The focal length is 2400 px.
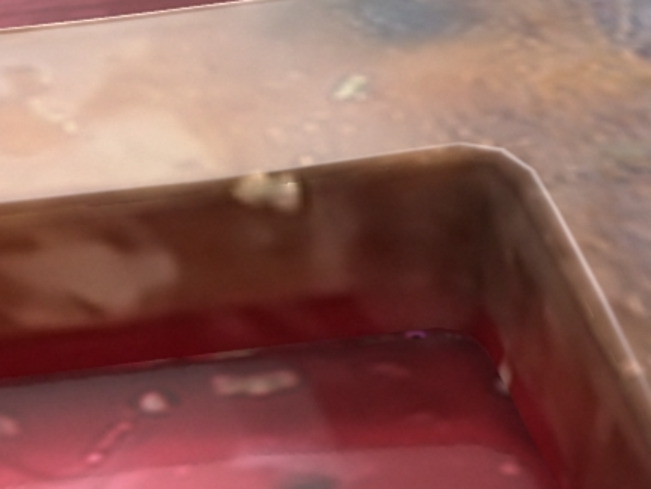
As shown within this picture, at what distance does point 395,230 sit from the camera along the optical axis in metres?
0.350

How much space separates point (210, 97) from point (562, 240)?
5.9 cm

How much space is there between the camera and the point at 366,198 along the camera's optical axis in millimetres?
346

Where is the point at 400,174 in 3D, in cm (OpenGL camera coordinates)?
(1.1, 1.0, -34.6)

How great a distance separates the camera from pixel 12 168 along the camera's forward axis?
33.9cm

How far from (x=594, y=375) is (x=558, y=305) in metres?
0.014

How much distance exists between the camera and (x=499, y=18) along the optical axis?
37.8 centimetres

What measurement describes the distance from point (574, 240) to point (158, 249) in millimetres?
59

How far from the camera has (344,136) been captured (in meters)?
0.350

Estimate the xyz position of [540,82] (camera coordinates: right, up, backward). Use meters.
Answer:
(0.033, 0.025, -0.364)

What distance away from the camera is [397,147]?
34.8 cm

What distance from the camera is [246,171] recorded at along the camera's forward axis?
0.343 meters

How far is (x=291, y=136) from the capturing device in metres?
0.349

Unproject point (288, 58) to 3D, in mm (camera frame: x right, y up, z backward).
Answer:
(-6, 28, -363)

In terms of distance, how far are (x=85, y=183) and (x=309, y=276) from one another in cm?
3.7

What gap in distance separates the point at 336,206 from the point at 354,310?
19mm

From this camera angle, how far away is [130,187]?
0.338 m
